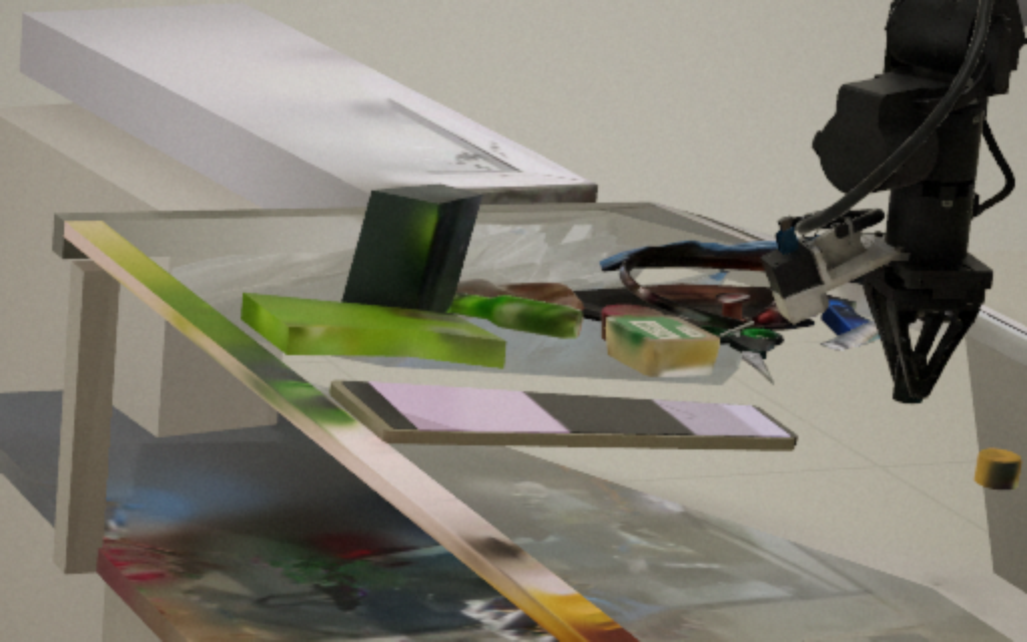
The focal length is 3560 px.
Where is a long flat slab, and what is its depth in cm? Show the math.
Position in the image: (384, 410)
Endpoints: (347, 410), (798, 438)
Size in the image = √((798 - 347)² + (438 - 410)²) = 452 px
Actual size ≈ 29.5 cm
Depth = focal length · actual size / size in the image = 3560 · 29.5 / 452 = 232.3 cm
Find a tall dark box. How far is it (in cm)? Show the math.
Position in the image: (400, 245)
Endpoints: (396, 306), (429, 184)
Size in the image = √((429 - 396)² + (306 - 184)²) = 126 px
Actual size ≈ 9.0 cm
Depth = focal length · actual size / size in the image = 3560 · 9.0 / 126 = 254.3 cm
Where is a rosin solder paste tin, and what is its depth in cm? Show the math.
Position in the image: (699, 350)
Endpoints: (605, 346), (720, 346)
Size in the image = 720 - 605 = 115 px
Actual size ≈ 8.4 cm
Depth = focal length · actual size / size in the image = 3560 · 8.4 / 115 = 260.0 cm
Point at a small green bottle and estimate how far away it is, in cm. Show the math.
Position in the image: (554, 315)
Endpoints: (453, 302), (581, 325)
Size in the image = √((581 - 453)² + (325 - 302)²) = 130 px
Actual size ≈ 9.6 cm
Depth = focal length · actual size / size in the image = 3560 · 9.6 / 130 = 262.9 cm
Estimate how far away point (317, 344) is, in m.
2.444
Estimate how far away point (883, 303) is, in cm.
246.6
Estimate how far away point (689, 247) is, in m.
2.639
